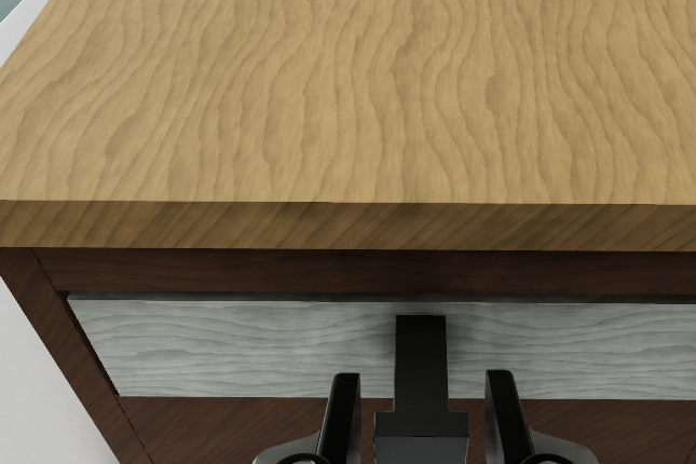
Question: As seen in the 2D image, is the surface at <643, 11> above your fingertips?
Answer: Yes.

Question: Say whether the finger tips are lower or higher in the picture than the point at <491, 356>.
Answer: Lower.

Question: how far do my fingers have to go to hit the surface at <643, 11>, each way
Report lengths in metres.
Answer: Right 0.058 m, then up 0.093 m, then forward 0.039 m.

